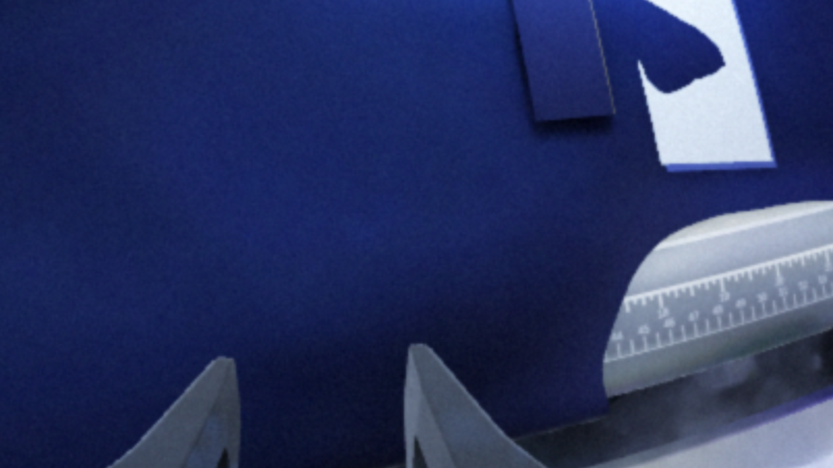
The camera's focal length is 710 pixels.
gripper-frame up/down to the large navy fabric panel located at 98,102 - up 0.002 metres
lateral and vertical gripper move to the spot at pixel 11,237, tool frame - left 0.103 metres, then down 0.031 metres
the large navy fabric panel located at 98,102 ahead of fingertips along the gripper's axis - 0.122 metres
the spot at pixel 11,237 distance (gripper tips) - 0.143 metres
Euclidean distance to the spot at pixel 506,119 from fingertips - 0.135 metres
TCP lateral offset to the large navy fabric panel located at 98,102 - left 0.075 metres
